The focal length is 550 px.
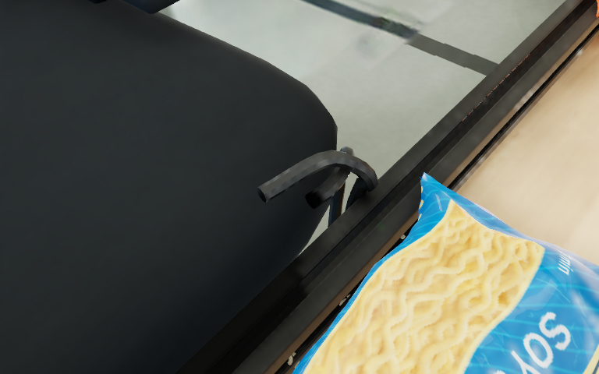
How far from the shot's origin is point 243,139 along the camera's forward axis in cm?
54.3

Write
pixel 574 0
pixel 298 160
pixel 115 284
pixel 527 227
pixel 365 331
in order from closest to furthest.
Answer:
pixel 365 331 → pixel 527 227 → pixel 574 0 → pixel 115 284 → pixel 298 160

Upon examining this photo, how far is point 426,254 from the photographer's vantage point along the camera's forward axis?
15.3 centimetres

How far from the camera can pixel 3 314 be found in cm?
41.9

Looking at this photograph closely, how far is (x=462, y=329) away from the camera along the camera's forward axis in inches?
5.57

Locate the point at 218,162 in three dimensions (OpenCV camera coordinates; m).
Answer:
(-0.077, -0.023, 0.523)

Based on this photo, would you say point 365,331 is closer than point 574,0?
Yes

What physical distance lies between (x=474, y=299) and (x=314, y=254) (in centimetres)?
5.6

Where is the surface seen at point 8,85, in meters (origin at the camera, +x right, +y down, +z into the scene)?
(-0.323, -0.113, 0.607)

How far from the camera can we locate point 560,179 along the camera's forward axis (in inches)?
8.92

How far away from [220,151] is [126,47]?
0.749 ft

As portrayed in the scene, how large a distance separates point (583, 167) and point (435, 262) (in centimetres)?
11.6

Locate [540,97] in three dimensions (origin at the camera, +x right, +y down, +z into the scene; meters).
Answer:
(0.114, -0.043, 0.258)

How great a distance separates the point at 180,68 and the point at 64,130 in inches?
5.80

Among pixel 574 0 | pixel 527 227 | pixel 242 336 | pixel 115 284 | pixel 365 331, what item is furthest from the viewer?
pixel 115 284

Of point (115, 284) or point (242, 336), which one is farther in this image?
point (115, 284)

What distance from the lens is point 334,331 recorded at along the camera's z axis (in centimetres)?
13.9

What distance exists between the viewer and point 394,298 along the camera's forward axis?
0.484 ft

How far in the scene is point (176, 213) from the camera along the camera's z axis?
0.485 meters

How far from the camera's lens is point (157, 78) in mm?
608

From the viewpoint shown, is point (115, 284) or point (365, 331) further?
point (115, 284)

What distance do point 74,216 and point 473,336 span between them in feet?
1.359

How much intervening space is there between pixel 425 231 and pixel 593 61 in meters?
0.184
